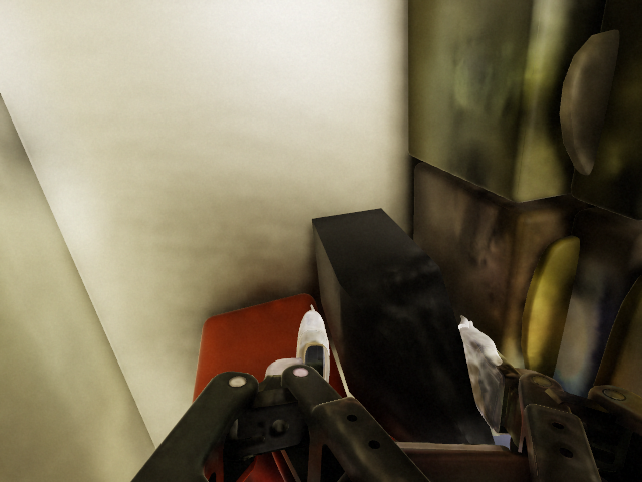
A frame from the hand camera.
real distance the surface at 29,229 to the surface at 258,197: 10.9 cm.
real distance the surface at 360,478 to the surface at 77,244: 19.8 cm.
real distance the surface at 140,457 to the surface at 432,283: 22.7 cm.
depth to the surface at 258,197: 21.3 cm.
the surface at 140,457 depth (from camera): 24.6 cm.
